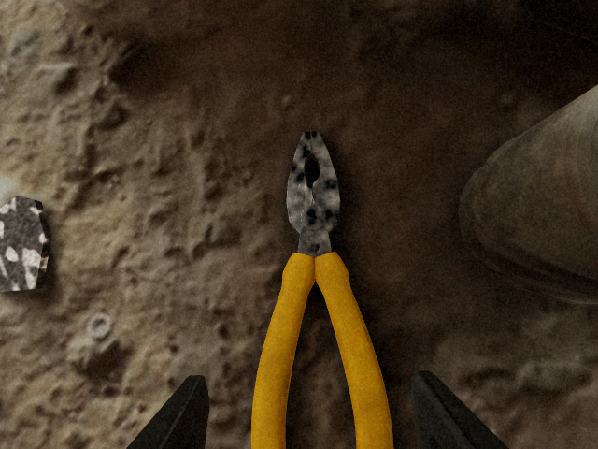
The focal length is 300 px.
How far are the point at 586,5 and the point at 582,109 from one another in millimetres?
98

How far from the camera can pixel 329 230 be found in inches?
5.90

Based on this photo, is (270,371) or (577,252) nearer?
(577,252)

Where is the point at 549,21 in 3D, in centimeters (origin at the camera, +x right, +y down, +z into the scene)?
(12.3, -10.0, 16.1)

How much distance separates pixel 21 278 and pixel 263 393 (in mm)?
144

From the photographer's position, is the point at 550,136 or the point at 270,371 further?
the point at 270,371

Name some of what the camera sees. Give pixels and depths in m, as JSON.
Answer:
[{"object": "yellow handled pliers", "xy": [323, 212], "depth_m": 0.151}]

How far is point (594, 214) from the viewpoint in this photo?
0.084 m

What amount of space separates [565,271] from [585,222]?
0.075 feet

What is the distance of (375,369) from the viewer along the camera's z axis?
0.137m

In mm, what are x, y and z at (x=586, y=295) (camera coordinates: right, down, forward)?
(92, 23, 106)

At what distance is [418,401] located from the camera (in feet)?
0.294

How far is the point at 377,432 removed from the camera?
0.132 meters

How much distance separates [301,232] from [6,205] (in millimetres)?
169

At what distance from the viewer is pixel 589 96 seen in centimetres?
9.2

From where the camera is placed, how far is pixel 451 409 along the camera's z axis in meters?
0.076

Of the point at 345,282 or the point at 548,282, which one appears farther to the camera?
the point at 345,282

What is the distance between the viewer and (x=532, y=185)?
0.100m
